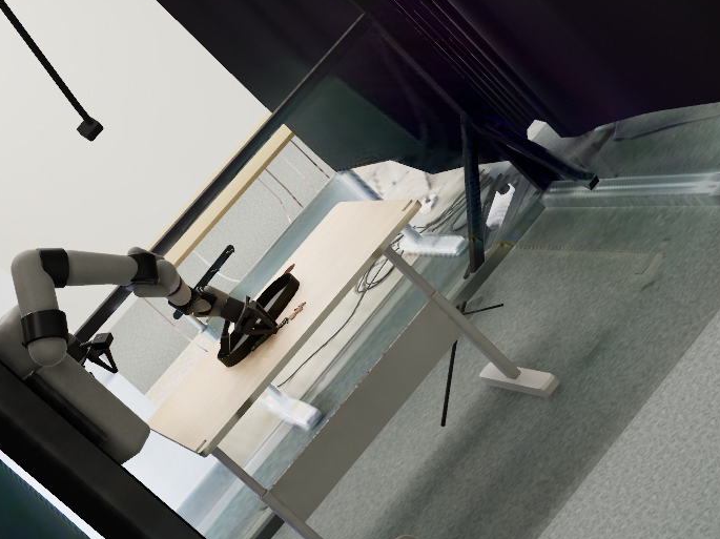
Input: Quick one: depth of the surface at 94,270?
Output: 3.6 m
Input: Report the depth value at the surface at 285,133.
Output: 5.6 m
Input: What depth would a depth sensor at the camera report for the oval tray seen at 276,303?
Output: 4.2 m
Input: I'm wondering how far the surface at 43,481 is from the oval tray seen at 276,303.
Output: 0.9 m
